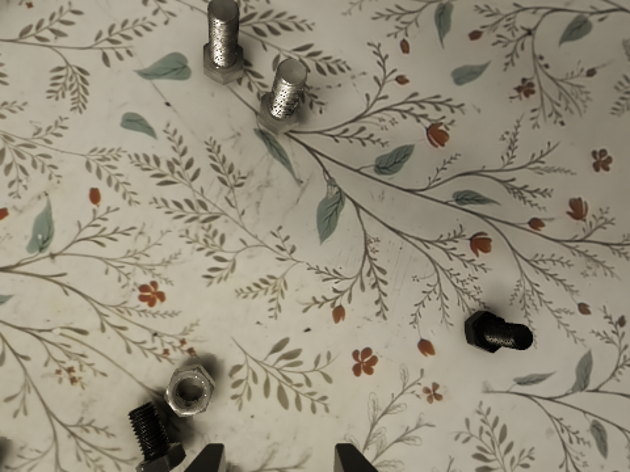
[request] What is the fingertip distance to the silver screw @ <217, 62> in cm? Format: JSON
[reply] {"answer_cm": 20.3}
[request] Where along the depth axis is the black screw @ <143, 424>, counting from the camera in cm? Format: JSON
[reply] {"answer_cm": 19.2}
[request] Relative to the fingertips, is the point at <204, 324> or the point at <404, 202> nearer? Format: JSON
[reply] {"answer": "point at <204, 324>"}
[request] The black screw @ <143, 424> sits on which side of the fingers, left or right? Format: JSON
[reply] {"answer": "left"}
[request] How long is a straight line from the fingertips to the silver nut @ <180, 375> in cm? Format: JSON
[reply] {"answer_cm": 11.8}
